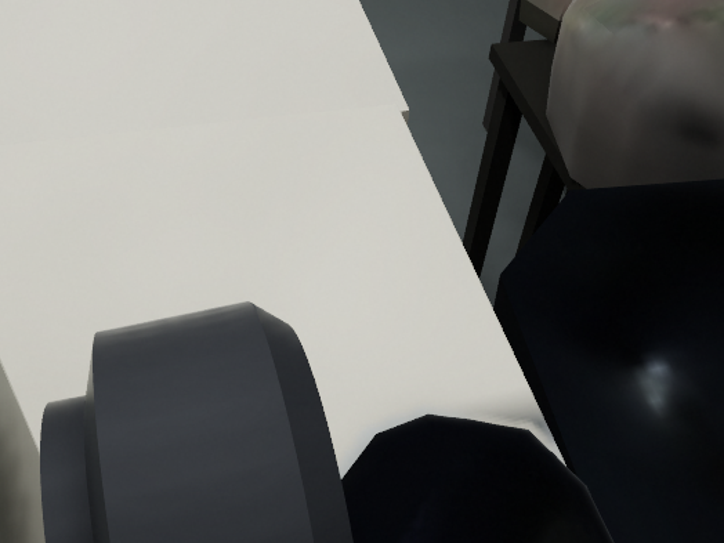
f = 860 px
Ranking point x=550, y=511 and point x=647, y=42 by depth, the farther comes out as point x=647, y=42.
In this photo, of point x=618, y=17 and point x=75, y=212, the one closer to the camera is point x=75, y=212.
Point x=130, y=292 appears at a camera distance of 41 cm.
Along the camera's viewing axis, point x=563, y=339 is 47 cm out.
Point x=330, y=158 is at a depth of 48 cm.
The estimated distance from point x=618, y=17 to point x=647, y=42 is 5 cm.
